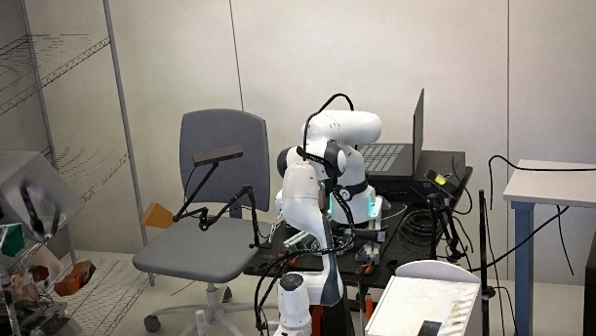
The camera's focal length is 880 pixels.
camera to the laptop at (x=404, y=165) distance pls about 3.35 metres
What is the distance between the camera and the surface at (x=401, y=175)? about 3.25 metres
The surface at (x=493, y=40) to the laptop at (x=404, y=165), how far? about 0.74 metres
What's the camera's distance to the surface at (x=493, y=40)? about 3.67 metres
Estimate depth: the surface at (x=222, y=57). about 4.07 metres
Is the surface at (x=306, y=130) located more distant from the camera compared to the surface at (x=407, y=35)? no
Work out whether the surface at (x=367, y=231) or the surface at (x=570, y=62) is the more distant one. the surface at (x=570, y=62)
